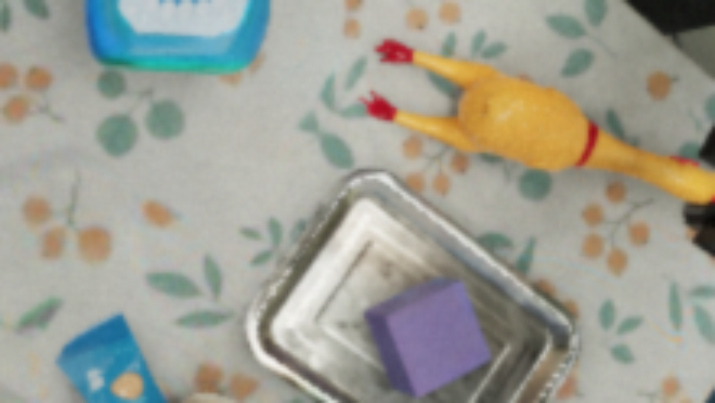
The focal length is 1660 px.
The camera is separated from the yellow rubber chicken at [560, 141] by 4.4 ft.
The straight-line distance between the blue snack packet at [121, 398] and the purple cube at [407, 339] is 0.7 ft.
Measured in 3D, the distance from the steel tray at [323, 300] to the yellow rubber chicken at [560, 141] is 0.8 ft.
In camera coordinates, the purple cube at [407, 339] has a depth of 4.2 ft.
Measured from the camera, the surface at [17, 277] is 4.2 ft away.
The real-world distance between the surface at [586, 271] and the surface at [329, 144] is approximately 0.8 ft.
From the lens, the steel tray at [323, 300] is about 4.4 ft away.
